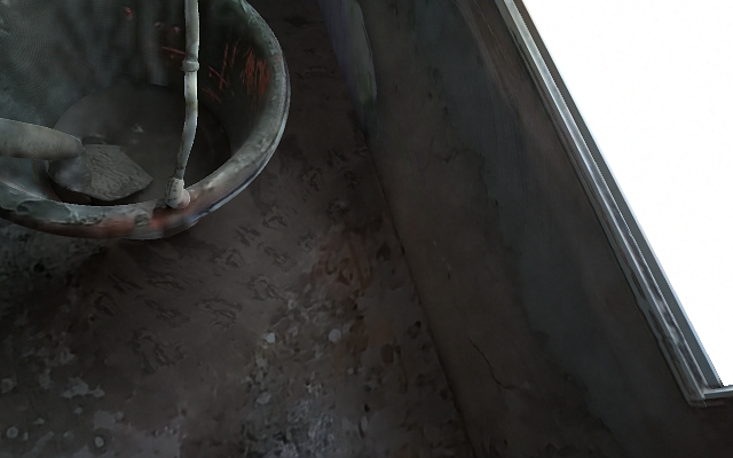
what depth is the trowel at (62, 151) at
0.443 m.
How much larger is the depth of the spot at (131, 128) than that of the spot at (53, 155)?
0.151 m.
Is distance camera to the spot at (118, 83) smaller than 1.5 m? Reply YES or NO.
YES.
